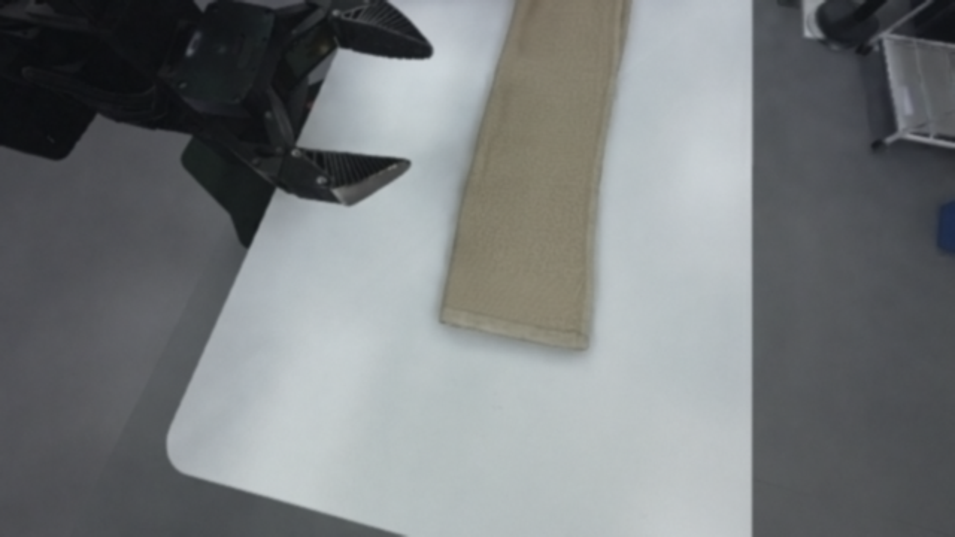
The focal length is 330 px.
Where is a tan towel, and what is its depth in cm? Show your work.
Position in the image: (514, 275)
Edge pixels: (473, 159), (601, 175)
Span in the image = √((601 − 473)² + (175 − 159)²) = 129 px
Physical span ≈ 16.2 cm
Depth = focal length × physical span / span in the image = 330 × 16.2 / 129 = 41.4 cm
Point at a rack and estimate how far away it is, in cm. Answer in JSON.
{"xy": [936, 118], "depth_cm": 120.6}
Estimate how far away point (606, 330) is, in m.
0.38
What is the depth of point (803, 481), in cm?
103.8
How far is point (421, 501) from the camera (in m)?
0.33
